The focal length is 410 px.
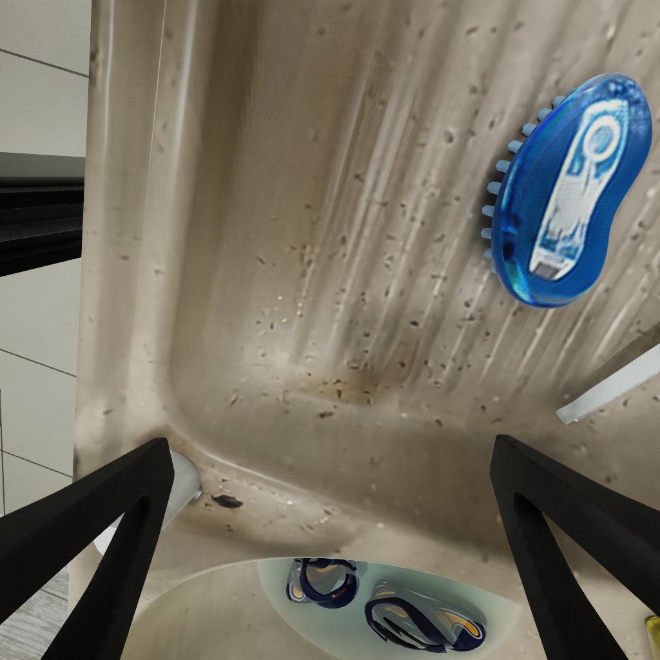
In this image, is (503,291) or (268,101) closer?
(268,101)

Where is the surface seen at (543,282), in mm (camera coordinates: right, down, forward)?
(109, -24, 212)

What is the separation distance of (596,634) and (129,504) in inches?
3.95

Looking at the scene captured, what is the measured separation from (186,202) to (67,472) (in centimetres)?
178.9

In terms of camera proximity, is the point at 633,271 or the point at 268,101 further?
the point at 633,271

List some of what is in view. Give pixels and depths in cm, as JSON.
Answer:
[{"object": "navy sandal", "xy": [475, 631], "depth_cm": 46.1}, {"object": "blue scrubbing brush", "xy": [551, 263], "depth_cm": 20.7}]

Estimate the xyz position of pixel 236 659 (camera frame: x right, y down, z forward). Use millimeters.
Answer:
(-108, 382, 477)

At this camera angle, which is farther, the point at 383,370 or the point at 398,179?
the point at 383,370

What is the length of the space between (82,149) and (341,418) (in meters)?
1.233

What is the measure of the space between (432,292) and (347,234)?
0.062 meters

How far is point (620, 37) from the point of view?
199 millimetres

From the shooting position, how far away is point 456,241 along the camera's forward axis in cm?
23.6

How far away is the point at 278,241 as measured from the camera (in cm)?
23.8

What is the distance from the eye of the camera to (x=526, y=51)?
20.0cm

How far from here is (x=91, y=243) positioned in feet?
0.622

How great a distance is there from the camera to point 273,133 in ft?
0.703

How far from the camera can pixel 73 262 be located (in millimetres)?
1262

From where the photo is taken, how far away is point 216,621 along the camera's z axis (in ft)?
1.518
